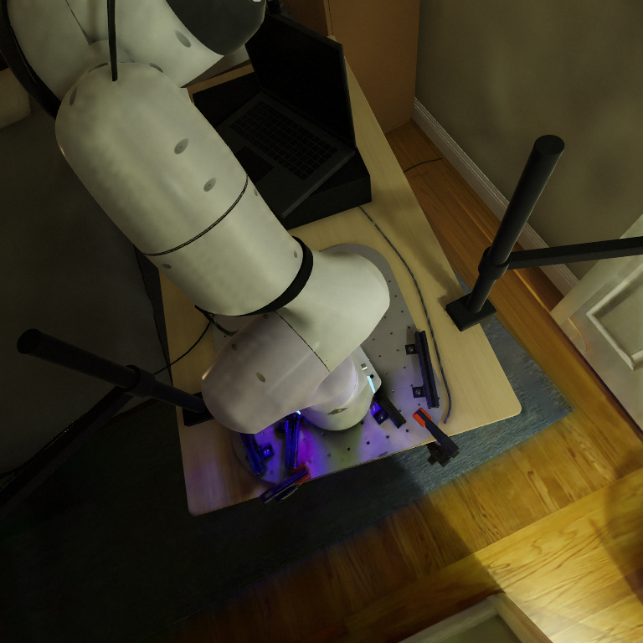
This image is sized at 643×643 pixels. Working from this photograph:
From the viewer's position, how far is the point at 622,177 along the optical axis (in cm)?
121.3

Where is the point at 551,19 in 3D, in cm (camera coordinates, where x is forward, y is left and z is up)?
(119.2, -71.8, 94.4)

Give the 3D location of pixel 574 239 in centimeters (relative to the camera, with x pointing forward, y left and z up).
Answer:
(152.9, -101.5, 33.1)

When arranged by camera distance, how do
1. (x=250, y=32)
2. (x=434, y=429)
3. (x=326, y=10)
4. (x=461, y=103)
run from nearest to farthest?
(x=250, y=32) → (x=434, y=429) → (x=326, y=10) → (x=461, y=103)

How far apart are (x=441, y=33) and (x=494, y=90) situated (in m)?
0.41

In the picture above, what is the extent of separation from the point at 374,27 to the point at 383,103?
0.40 m

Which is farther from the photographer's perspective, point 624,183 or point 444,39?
point 444,39

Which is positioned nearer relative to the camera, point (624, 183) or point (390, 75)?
point (624, 183)

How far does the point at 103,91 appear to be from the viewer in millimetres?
232

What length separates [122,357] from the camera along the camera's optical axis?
138.5 cm

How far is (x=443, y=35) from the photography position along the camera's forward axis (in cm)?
170.5

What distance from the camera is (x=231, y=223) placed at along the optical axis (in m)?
0.29

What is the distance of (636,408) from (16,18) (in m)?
1.91

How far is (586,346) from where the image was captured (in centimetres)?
155.4

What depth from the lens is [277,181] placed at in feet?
2.84

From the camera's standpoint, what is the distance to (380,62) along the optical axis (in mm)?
1869

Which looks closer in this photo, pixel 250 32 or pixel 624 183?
pixel 250 32

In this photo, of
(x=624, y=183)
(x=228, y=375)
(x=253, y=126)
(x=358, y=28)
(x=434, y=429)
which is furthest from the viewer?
(x=358, y=28)

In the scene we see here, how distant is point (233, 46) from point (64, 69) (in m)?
0.12

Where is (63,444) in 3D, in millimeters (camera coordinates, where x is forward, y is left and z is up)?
(551, 373, -178)

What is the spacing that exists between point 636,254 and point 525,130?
1175mm

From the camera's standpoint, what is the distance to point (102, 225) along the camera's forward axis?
5.576 feet

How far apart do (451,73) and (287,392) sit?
1947 mm
